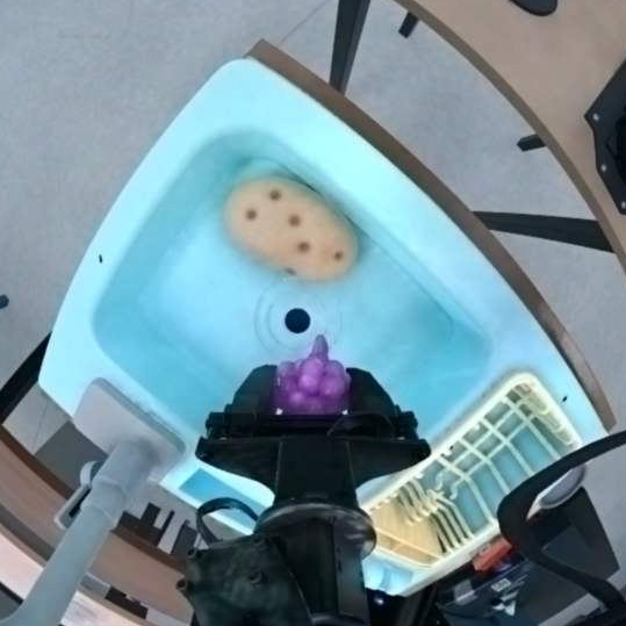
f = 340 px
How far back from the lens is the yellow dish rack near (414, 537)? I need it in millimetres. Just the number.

234

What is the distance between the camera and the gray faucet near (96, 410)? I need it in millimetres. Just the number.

186

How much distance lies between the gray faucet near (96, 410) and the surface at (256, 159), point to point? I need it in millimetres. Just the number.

195

